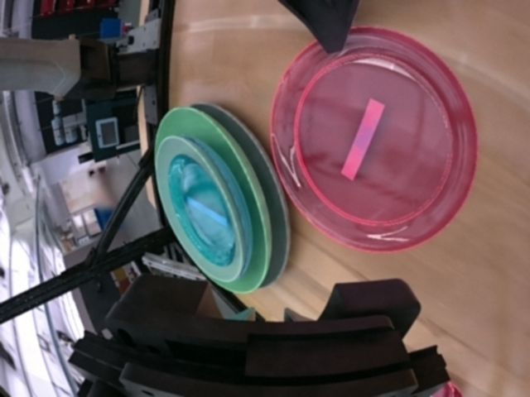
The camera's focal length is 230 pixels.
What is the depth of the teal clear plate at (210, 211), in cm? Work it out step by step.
Physical size ≈ 15.9 cm
Edge pixels: (177, 154), (227, 265)
Apparent size = √((227 - 177)² + (265 - 154)²) = 122 px
Distance from the camera = focal length · physical size / apparent size = 230 · 15.9 / 122 = 30.0 cm
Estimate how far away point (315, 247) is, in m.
0.222
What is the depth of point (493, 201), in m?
0.094
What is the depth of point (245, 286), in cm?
28.2
